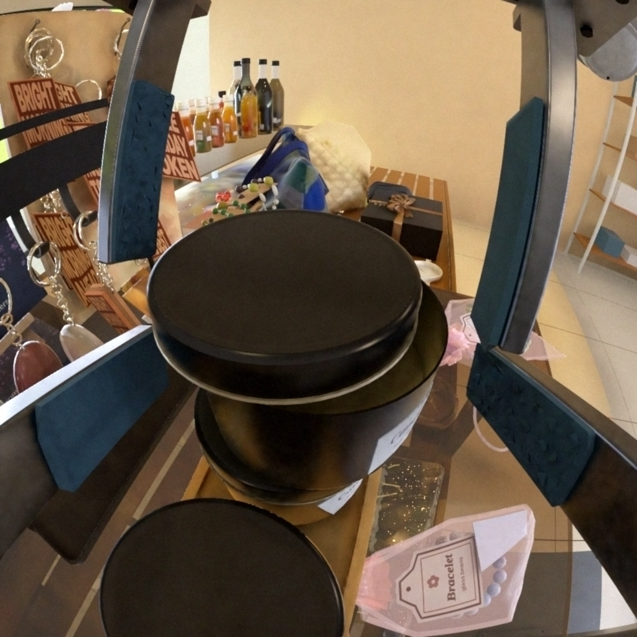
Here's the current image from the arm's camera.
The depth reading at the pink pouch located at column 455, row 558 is 12.3cm.
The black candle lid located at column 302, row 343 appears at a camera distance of 5.5cm.
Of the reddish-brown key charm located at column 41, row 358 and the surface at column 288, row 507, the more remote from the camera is the reddish-brown key charm located at column 41, row 358.
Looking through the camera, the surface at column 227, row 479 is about 8.8cm away.
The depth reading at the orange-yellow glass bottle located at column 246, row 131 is 99.1cm.
